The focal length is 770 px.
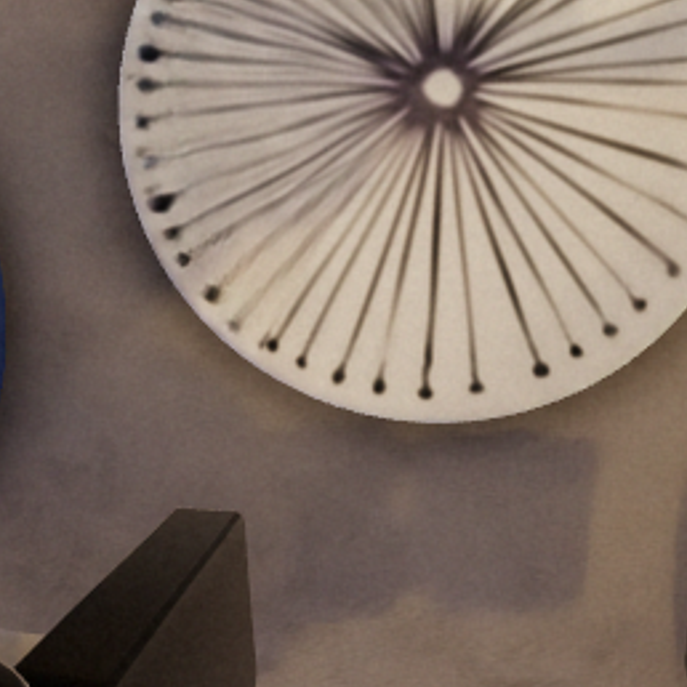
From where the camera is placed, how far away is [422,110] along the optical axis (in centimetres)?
11.0

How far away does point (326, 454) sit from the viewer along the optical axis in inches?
5.21

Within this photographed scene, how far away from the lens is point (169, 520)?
0.240 ft

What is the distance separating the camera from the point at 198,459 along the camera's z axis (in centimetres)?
13.6

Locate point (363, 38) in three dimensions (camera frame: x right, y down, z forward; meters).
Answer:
(0.002, -0.045, 0.109)

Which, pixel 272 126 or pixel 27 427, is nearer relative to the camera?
pixel 272 126

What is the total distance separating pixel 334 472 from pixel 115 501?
0.042m

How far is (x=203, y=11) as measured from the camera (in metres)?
0.111

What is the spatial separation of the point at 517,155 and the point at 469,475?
55mm

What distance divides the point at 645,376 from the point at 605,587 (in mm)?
41

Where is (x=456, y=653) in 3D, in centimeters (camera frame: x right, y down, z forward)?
(2.0, 6.0, 13.8)

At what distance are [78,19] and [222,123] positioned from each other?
0.037 metres

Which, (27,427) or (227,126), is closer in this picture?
(227,126)

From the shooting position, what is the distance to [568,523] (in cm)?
13.0

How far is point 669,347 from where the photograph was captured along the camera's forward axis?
0.121 m

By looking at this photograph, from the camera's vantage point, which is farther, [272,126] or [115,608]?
[272,126]

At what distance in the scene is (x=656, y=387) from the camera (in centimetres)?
12.3
